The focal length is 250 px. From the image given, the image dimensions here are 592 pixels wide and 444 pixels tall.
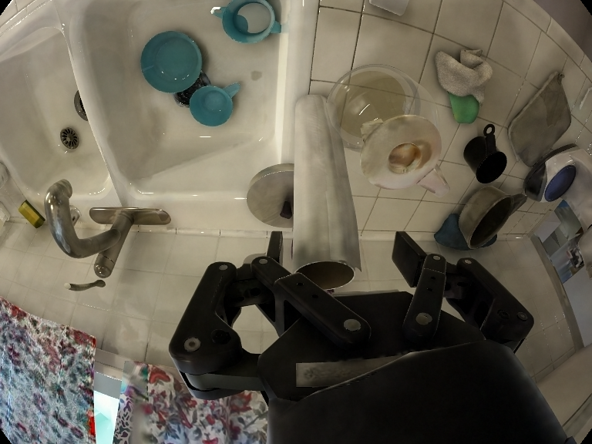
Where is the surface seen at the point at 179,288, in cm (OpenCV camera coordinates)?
(-24.4, 13.9, 46.8)

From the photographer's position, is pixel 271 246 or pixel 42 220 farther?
pixel 42 220

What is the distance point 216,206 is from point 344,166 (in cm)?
34.9

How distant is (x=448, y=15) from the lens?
21.9 cm

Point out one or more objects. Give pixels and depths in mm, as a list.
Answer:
- blue cup [203,105]: 513 mm
- clear round container [377,136]: 233 mm
- teal dish [173,68]: 436 mm
- whitish tube roll [321,191]: 191 mm
- kitchen sponge [35,216]: 474 mm
- pan [475,220]: 441 mm

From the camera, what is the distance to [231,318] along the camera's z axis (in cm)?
10.9

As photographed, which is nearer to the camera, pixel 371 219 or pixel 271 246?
pixel 271 246

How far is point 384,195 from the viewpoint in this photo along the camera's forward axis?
49.5 centimetres

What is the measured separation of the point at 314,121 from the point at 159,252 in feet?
1.51

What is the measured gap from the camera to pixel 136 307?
1.392 ft

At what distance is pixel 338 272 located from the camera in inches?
7.39

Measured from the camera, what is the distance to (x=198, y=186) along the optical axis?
1.632ft

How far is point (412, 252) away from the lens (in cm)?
13.3

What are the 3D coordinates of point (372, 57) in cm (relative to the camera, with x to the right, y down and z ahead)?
(10.8, -23.2, 28.6)

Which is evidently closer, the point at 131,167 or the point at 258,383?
the point at 258,383

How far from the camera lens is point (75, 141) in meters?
0.53

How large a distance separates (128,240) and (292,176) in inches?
17.62

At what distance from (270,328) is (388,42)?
1.683ft
